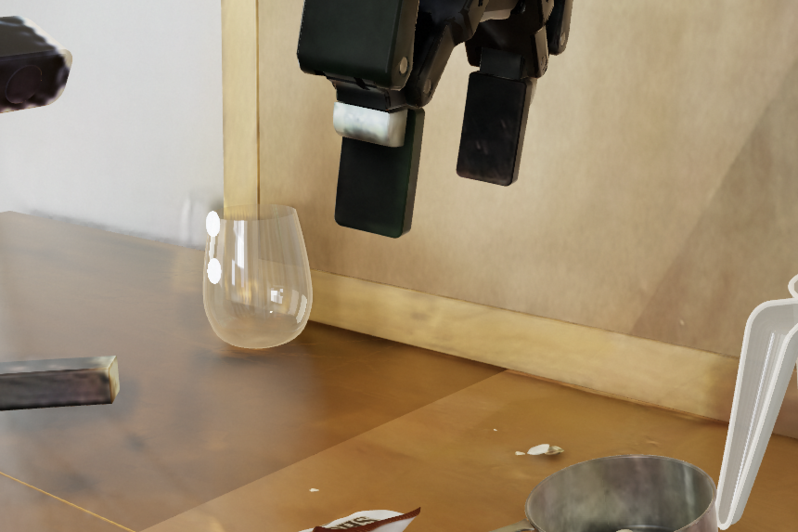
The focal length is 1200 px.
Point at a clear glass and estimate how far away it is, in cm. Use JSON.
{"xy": [257, 250], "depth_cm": 83.8}
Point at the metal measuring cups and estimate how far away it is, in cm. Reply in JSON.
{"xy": [597, 489], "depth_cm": 56.7}
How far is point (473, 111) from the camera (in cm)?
42.1
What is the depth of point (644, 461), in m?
0.561
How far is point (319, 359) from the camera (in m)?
0.850
